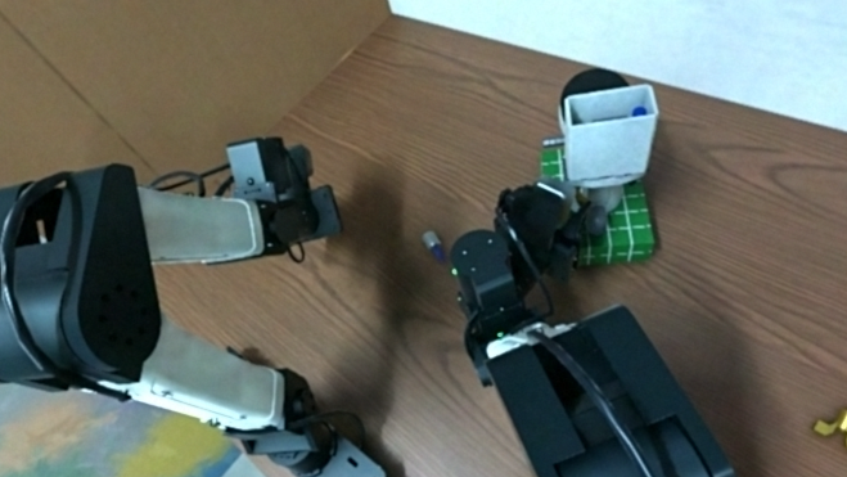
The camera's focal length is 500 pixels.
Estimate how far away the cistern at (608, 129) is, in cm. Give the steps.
Actual size: about 8.6 cm
Endpoints: (604, 91), (614, 174)
Size in pixels = sqrt((614 - 604)^2 + (174 - 91)^2) = 84 px
Distance from the camera = focal length * actual size / size in pixels = 500 * 8.6 / 84 = 51.2 cm
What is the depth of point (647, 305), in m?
0.648
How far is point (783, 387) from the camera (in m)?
0.562
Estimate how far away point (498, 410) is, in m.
0.628
